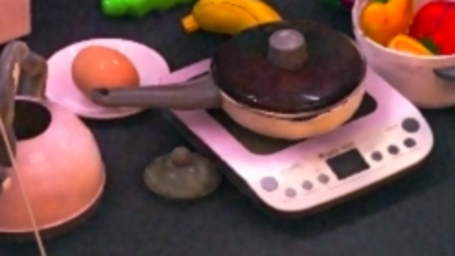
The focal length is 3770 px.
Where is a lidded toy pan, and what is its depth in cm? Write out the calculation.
Location: (303, 76)
Endpoints: (210, 69), (366, 69)
Size in pixels = 366 - 210 = 156 px
True size ~ 11.5 cm
Depth = focal length * true size / size in pixels = 3770 * 11.5 / 156 = 277.9 cm
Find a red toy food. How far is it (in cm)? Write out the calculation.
Location: (420, 30)
Endpoints: (424, 45), (437, 0)
Size in pixels = sqrt((437 - 424)**2 + (45 - 0)**2) = 47 px
True size ~ 3.7 cm
Depth = focal length * true size / size in pixels = 3770 * 3.7 / 47 = 296.8 cm
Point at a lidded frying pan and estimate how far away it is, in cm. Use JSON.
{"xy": [201, 91], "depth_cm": 279.8}
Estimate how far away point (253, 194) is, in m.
2.761
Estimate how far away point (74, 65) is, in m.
2.879
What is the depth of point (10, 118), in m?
2.720
